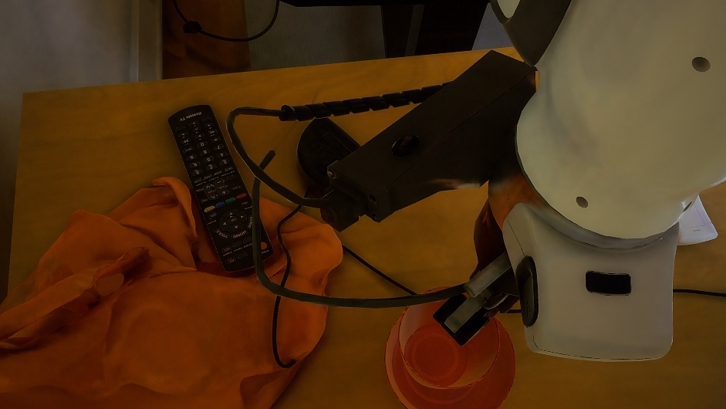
The camera sees the point at <381, 56> at a depth of 66 inches.
With the point at <226, 378> set to zero depth, the point at <366, 58> sits at 47 inches.
The z-distance from the camera to the black remote control at <201, 166> is 25 inches.
The point at <298, 9> sits 68 inches from the camera.
The black remote control at <201, 166> lies at a distance from the point at <79, 62> of about 24 inches.
